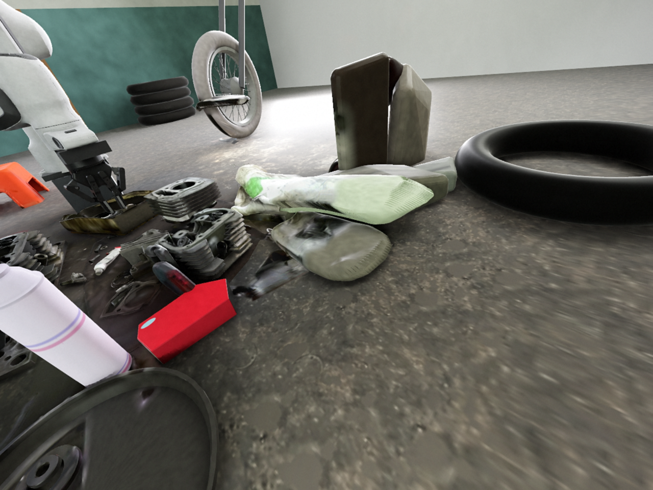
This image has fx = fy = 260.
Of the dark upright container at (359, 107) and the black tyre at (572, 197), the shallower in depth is the black tyre.
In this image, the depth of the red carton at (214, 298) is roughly forty-two centimetres.
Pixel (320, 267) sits forty-seven centimetres from the camera.
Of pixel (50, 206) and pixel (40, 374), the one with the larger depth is pixel (50, 206).
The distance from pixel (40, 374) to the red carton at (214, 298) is twenty-eight centimetres.
